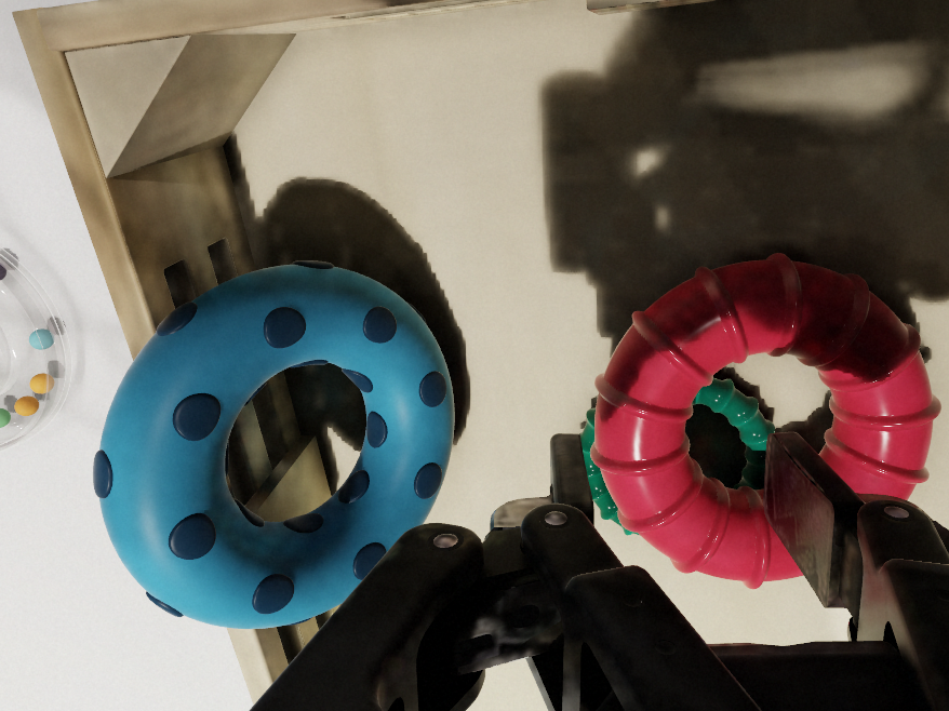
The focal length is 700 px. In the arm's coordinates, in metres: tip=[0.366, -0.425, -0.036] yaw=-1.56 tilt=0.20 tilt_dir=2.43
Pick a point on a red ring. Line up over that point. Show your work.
Red ring: pixel (896, 439)
Where the gripper would land: (666, 427)
Error right in the picture ≈ 0.061 m
Error up in the picture ≈ -0.004 m
Picture right, in the arm's axes = (cos(yaw), sin(yaw)) = (cos(-1.56), sin(-1.56)) = (0.011, -1.000)
Picture up, in the arm's axes = (-sin(yaw), cos(yaw)) = (1.000, 0.011)
Move = error right × picture right + error up × picture up = 0.061 × (0.011, -1.000) + (-0.004) × (1.000, 0.011) = (-0.003, -0.061) m
Goal = tip + move = (0.366, -0.425) + (-0.003, -0.061) = (0.363, -0.486) m
Length of the move = √((-0.003)² + (-0.061)²) = 0.061 m
Lined up before the move (within 0.02 m)? 0.061 ≥ 0.02, so no
